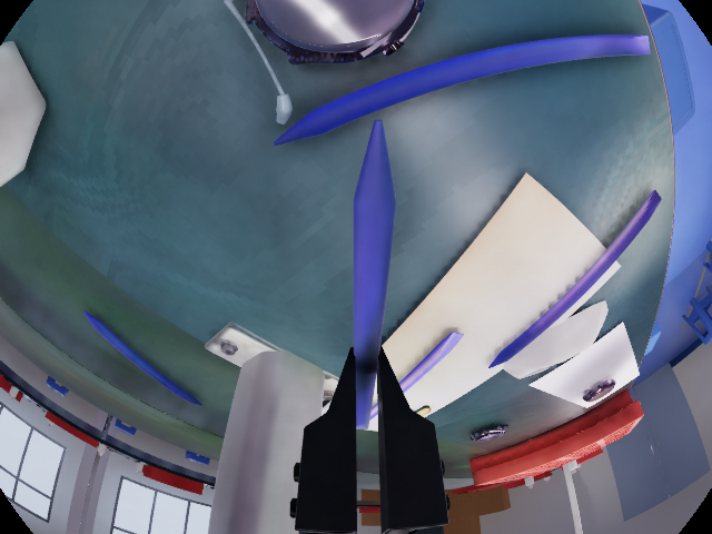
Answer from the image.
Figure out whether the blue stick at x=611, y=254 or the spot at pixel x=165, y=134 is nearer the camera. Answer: spot at pixel x=165, y=134
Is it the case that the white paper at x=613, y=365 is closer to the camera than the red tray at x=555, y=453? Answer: yes
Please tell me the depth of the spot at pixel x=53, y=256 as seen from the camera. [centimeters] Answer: 11.9
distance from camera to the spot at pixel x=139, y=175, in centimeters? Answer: 9.1
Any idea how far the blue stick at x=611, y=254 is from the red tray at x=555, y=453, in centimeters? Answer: 45.0
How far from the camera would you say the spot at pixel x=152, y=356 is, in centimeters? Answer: 19.0
